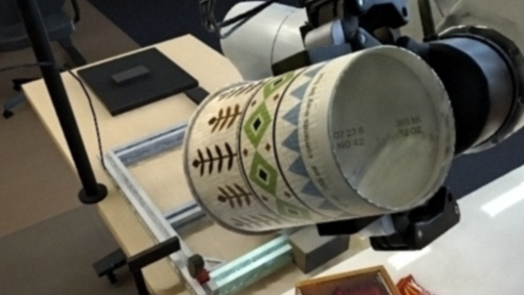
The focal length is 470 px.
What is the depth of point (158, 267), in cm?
90.6
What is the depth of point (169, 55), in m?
1.602
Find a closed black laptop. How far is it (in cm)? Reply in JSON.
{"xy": [167, 86], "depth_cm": 139.4}
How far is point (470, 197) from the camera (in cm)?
79.3
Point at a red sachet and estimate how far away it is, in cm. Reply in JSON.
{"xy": [408, 290], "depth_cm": 65.0}
